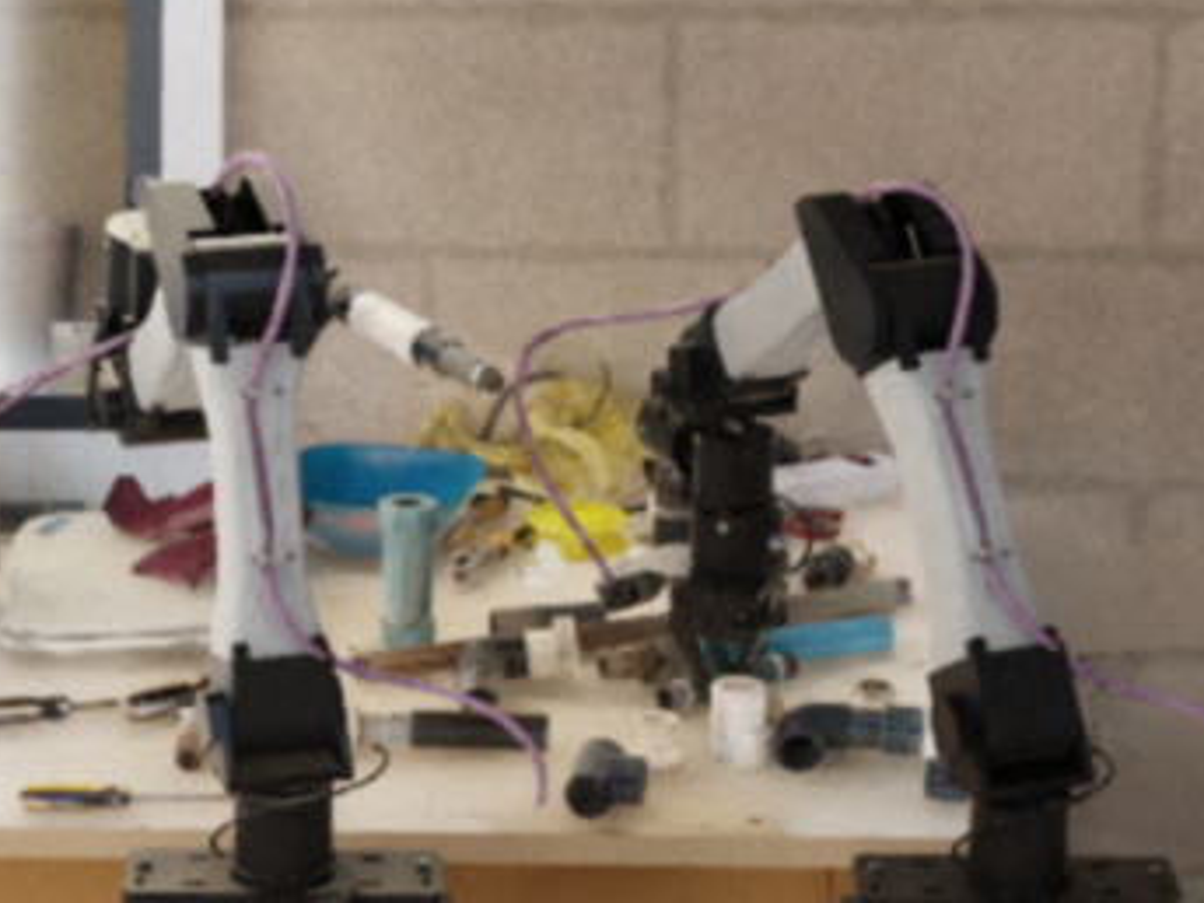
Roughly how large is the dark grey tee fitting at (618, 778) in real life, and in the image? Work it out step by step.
Physical size ≈ 5.3 cm
Edges: (571, 778), (647, 778)
Size in the image = 647 − 571 = 76 px
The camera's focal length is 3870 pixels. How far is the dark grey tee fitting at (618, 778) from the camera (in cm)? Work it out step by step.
Depth = focal length × physical size / size in the image = 3870 × 5.3 / 76 = 269.9 cm
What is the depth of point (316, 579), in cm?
308.7
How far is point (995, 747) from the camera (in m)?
2.383
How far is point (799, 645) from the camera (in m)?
2.884
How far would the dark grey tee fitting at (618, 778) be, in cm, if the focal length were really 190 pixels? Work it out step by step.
Depth = focal length × physical size / size in the image = 190 × 5.3 / 76 = 13.2 cm
